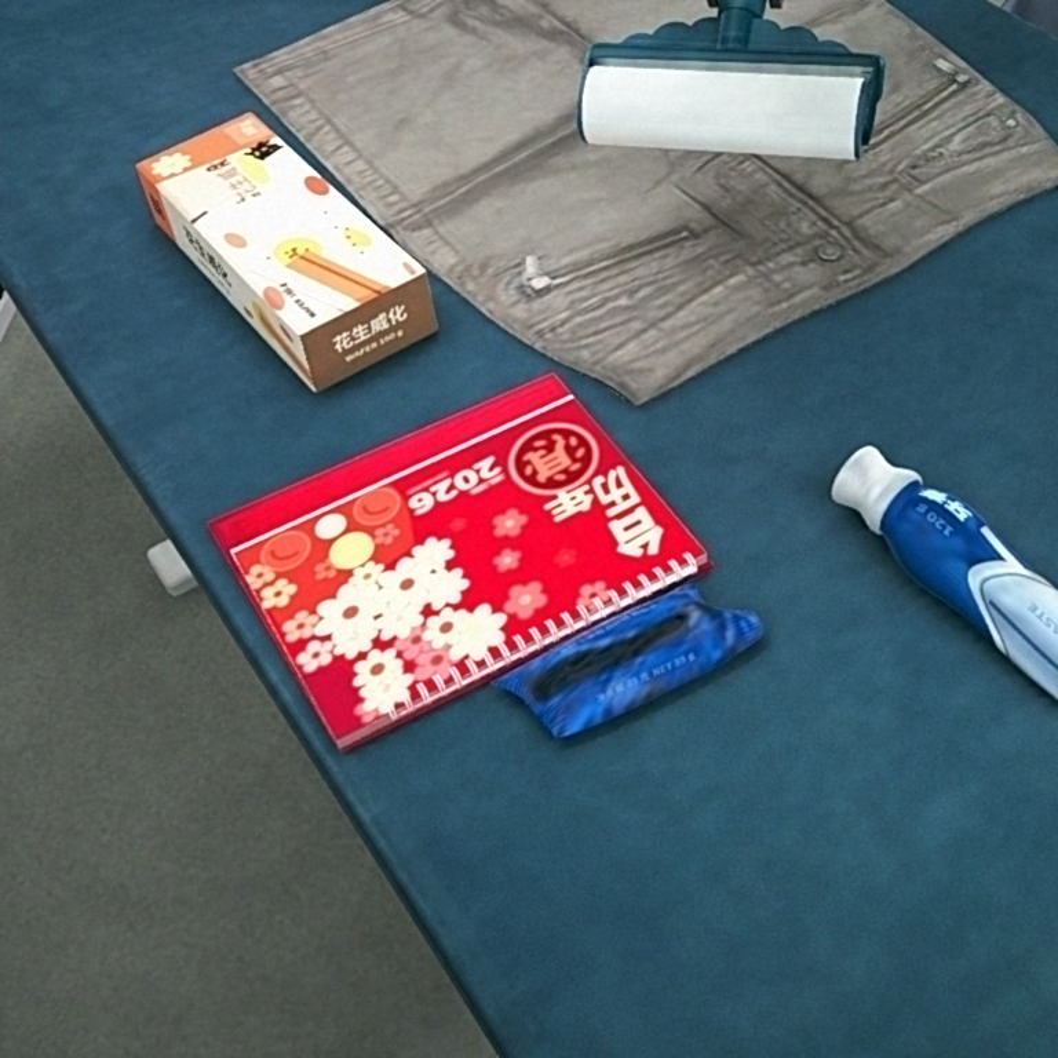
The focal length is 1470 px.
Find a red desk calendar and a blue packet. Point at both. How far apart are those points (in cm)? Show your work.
Red desk calendar: pixel (491, 590), depth: about 74.8 cm
Blue packet: pixel (656, 659), depth: about 70.3 cm
Gap in the image plane: about 8.6 cm
Depth gap = 74.8 - 70.3 = 4.5 cm
Straight-line distance = sqrt(gap in the image plane^2 + depth gap^2) = sqrt(8.6^2 + 4.5^2) = 9.7 cm
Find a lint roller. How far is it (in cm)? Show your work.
Location: (686, 75)
Opposite edges: (584, 66), (882, 84)
Span in the image = sqrt((882 - 584)^2 + (84 - 66)^2) = 299 px
Actual span: about 17.3 cm
Depth = focal length * actual span / span in the image = 1470 * 17.3 / 299 = 85.1 cm
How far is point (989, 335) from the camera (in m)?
0.846
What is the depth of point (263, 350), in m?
0.901
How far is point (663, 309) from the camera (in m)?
0.883
